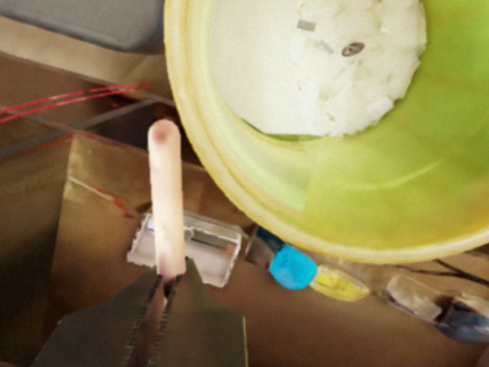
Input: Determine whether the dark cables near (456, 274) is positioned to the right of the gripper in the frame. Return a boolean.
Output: true
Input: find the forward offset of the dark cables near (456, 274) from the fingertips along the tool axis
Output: That'd be 0.259 m.
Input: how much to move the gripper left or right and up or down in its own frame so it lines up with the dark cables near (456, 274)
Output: Move the gripper 0.238 m to the right and 0.151 m down.
